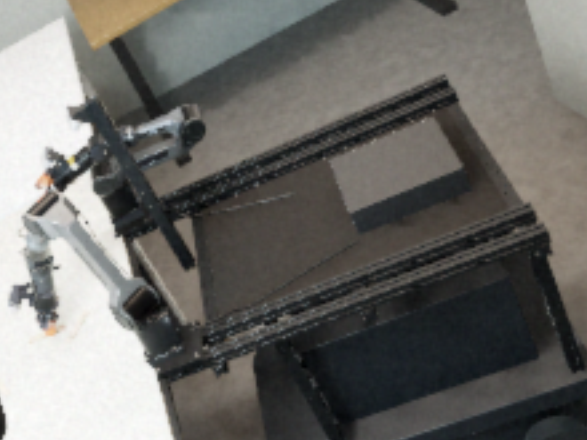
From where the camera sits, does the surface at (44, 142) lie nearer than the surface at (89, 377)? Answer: No.
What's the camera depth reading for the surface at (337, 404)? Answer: The surface at (337, 404) sits about 8 ft away.
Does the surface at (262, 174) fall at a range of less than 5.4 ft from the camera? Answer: No.
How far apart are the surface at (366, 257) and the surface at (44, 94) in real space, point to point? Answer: 6 ft
